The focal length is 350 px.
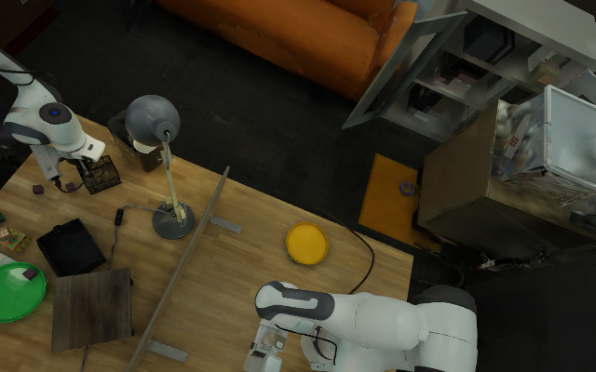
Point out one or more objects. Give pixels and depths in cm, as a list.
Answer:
- desk lamp (143, 125): 96.0 cm
- wooden cube (24, 239): 112.7 cm
- yellow plate (304, 249): 139.8 cm
- black drawer (72, 252): 117.4 cm
- wooden board (153, 347): 113.1 cm
- small dark brown stool (83, 301): 101.0 cm

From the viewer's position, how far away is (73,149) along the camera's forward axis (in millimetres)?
1027

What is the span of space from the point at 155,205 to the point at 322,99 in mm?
1748

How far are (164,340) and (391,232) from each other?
1.66 metres

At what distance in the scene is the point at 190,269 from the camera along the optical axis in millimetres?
1265

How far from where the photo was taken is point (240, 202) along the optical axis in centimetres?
142.4

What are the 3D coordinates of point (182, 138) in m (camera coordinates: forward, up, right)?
(2.272, 0.310, -0.743)

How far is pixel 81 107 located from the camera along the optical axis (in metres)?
2.17

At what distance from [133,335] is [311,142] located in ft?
5.69

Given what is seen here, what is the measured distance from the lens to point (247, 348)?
3.964 feet

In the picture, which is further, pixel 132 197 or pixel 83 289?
pixel 132 197

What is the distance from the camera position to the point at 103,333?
0.99 metres

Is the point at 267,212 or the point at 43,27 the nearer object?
the point at 267,212

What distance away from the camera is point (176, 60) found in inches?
98.83

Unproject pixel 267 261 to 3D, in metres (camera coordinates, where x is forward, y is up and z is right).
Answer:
(1.353, -0.292, -0.116)

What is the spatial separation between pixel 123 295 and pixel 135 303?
0.485 feet

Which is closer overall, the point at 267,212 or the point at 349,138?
the point at 267,212

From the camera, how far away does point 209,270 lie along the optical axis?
1.28 metres
